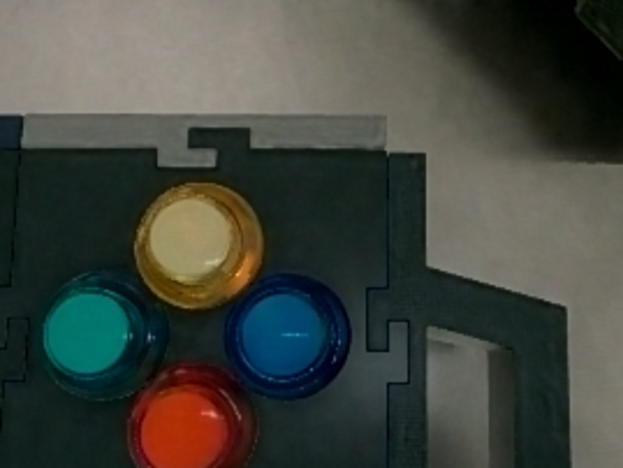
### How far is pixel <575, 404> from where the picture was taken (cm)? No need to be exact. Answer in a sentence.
Along the camera's viewing axis, pixel <575, 404> is 20 cm out.

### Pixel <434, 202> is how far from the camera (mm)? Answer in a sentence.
The distance between the lens and pixel <434, 202> is 228 mm.

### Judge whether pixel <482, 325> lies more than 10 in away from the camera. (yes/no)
no

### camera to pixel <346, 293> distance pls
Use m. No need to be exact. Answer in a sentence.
The estimated depth of pixel <346, 293> from the camera is 0.14 m.

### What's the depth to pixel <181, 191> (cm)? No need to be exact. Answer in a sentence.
Pixel <181, 191> lies at roughly 14 cm from the camera.

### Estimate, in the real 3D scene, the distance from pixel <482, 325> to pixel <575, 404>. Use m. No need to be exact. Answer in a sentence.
The distance separating pixel <482, 325> and pixel <575, 404> is roughly 0.11 m.

